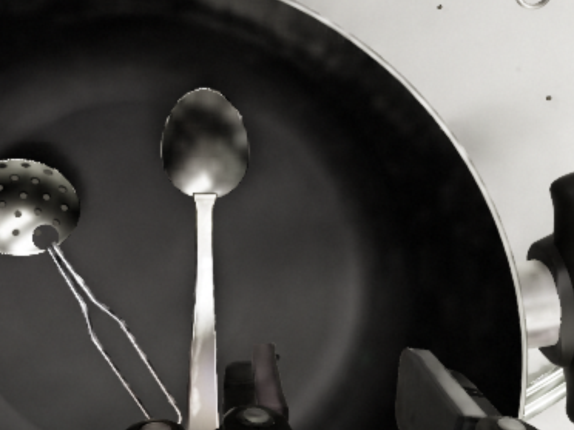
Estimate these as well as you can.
1. what depth is the spot at 344,108 at
Reply in plain English.
The z-distance from the camera to the spot at 344,108 is 24.8 centimeters.
2. how far is it the spot at 165,17 to the small silver skimmer at 27,185
Reply in plain English.
Measured point to point, the spot at 165,17 and the small silver skimmer at 27,185 are 9.1 centimeters apart.
3. How far is the spot at 425,194 from where the picture was taken? Reply in plain English.
The estimated depth of the spot at 425,194 from the camera is 23.0 centimeters.
4. How far back from the lens is the silver spoon at 209,119? Reply in plain English.
The camera sees the silver spoon at 209,119 at a depth of 24.7 centimeters.
5. Find the real distance, not the image one, between the silver spoon at 209,119 and the spot at 530,148. Reply in plain English.
In the real scene, the silver spoon at 209,119 and the spot at 530,148 are separated by 14.3 centimeters, point to point.
6. Is the small silver skimmer at 27,185 more distant from the camera than 20 centimeters? True or false?
true
